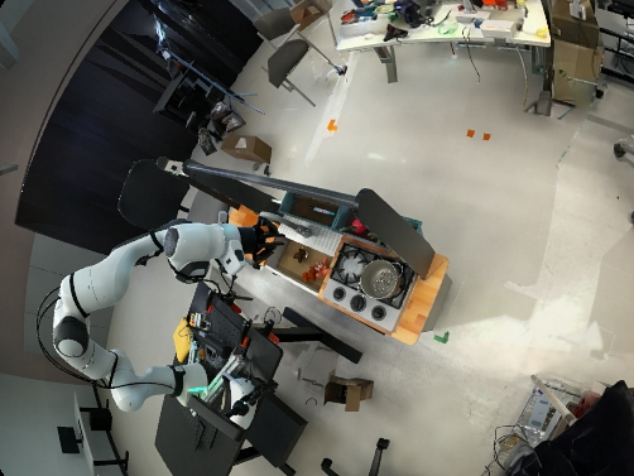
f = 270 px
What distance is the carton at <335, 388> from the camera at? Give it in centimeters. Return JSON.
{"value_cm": 125.9}

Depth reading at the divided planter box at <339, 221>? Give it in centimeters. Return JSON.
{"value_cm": 82.4}

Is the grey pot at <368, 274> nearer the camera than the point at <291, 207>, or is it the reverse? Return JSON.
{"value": "grey pot at <368, 274>"}

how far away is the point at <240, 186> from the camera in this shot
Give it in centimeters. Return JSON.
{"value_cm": 98.5}

